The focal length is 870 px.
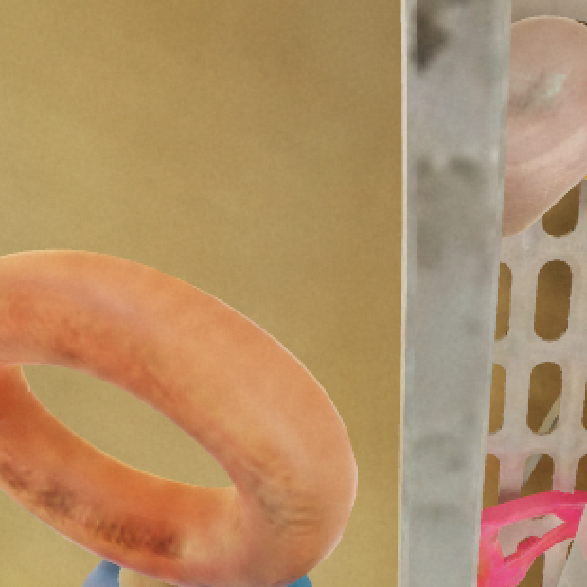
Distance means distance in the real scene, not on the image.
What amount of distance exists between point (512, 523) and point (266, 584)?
0.186 m

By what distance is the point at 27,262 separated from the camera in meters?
0.083

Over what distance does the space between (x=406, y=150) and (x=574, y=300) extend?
100 mm

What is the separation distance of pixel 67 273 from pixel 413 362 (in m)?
0.089

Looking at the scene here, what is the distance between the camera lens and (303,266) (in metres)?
0.264

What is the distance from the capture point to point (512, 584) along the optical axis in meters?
0.258

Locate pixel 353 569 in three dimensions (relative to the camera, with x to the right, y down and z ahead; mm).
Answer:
(22, 100, 307)

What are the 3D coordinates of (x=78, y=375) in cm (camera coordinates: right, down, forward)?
(-7.2, 2.8, 28.6)

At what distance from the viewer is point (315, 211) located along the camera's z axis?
257mm

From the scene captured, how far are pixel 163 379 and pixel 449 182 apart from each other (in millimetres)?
83

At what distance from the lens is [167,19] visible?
241 mm

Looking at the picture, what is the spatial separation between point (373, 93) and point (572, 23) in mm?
70

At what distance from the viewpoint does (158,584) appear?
97mm

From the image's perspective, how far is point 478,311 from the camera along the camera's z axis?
151mm

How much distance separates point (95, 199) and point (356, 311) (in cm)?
8.6

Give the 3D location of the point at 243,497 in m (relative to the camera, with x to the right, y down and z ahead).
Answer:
(-0.004, 0.018, 0.075)

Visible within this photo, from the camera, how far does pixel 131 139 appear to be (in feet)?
0.833

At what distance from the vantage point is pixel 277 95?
24.6 centimetres
